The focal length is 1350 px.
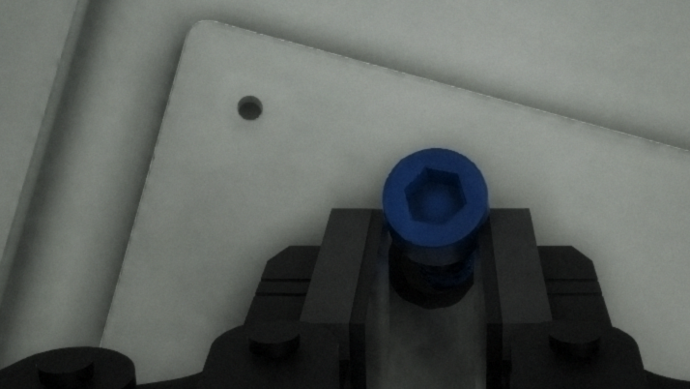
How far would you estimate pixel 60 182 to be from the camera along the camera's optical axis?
0.19 m

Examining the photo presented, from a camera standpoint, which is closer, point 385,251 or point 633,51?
point 385,251

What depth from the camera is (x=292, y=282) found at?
15.6 centimetres

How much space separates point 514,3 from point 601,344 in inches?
3.26

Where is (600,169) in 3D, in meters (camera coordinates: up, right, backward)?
(0.003, 0.035, -0.186)

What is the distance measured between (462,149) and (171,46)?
0.143 feet

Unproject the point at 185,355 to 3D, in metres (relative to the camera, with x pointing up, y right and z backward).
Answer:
(-0.021, -0.021, -0.178)

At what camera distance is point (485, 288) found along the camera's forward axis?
142mm

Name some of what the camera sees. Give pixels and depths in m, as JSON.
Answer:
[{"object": "small blue bolt", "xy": [431, 211], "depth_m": 0.164}]

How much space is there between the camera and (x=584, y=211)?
185 millimetres

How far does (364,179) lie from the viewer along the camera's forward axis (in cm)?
18.3

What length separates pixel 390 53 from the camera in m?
0.20

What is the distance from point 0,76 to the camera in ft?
0.60

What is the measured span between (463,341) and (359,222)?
0.03 metres

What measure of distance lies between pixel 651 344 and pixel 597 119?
0.03m

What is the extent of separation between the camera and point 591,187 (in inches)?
7.29

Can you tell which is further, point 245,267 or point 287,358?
point 245,267

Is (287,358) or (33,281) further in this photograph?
(33,281)
